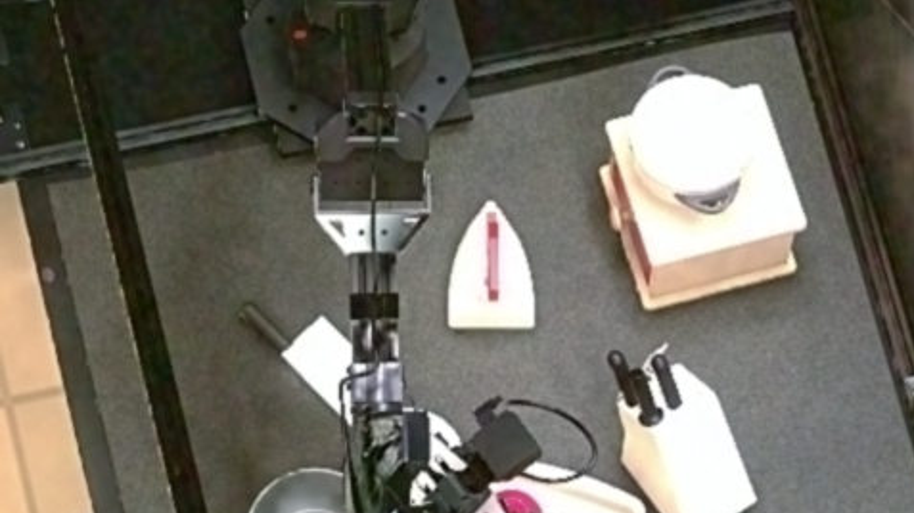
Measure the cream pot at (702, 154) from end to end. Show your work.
Physical size ≈ 11.9 cm
Opposite edges: (664, 198), (717, 80)
Size in pixels = √((717 − 664)² + (198 − 80)²) = 129 px
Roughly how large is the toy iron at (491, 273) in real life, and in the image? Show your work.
Physical size ≈ 12.4 cm
Opposite edges: (491, 200), (491, 330)
Size in pixels = 330 − 200 = 130 px
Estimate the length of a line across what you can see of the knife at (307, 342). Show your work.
Physical size ≈ 5.4 cm
Opposite edges: (289, 361), (329, 321)
Size in pixels = √((329 − 289)² + (361 − 321)²) = 57 px
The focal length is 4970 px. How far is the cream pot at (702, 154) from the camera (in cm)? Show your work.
Distance from the camera = focal length × physical size ÷ size in pixels = 4970 × 11.9 ÷ 129 = 458.5 cm
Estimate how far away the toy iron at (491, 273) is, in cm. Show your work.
Distance from the camera = focal length × physical size ÷ size in pixels = 4970 × 12.4 ÷ 130 = 474.1 cm
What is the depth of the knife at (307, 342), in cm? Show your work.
Distance from the camera = focal length × physical size ÷ size in pixels = 4970 × 5.4 ÷ 57 = 470.8 cm
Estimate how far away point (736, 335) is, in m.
4.62
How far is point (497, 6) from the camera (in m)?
4.72
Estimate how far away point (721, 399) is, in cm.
460.2
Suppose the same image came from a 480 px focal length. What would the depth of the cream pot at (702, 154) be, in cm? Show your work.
Distance from the camera = focal length × physical size ÷ size in pixels = 480 × 11.9 ÷ 129 = 44.3 cm
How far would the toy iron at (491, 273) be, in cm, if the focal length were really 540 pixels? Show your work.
Distance from the camera = focal length × physical size ÷ size in pixels = 540 × 12.4 ÷ 130 = 51.5 cm
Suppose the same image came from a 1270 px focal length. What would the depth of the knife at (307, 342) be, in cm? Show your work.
Distance from the camera = focal length × physical size ÷ size in pixels = 1270 × 5.4 ÷ 57 = 120.3 cm
